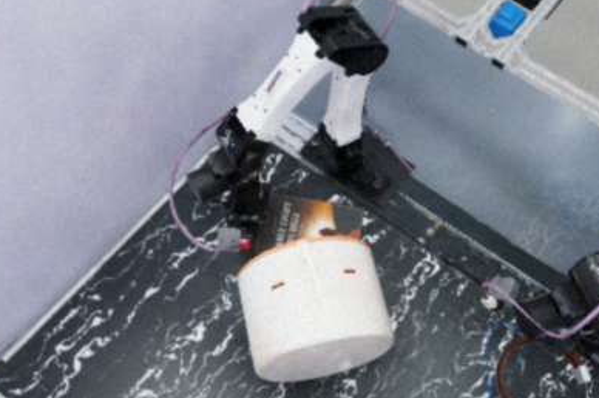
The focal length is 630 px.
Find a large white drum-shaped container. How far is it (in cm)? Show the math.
Position in the image: (341, 315)
Endpoints: (245, 324), (381, 290)
Size in pixels = sqrt((381 - 245)^2 + (324 - 290)^2) = 140 px
True size ≈ 22.8 cm
Depth = focal length * true size / size in pixels = 630 * 22.8 / 140 = 102.6 cm
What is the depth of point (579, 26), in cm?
258.3
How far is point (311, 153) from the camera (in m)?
1.34
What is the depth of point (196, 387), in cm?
114.8
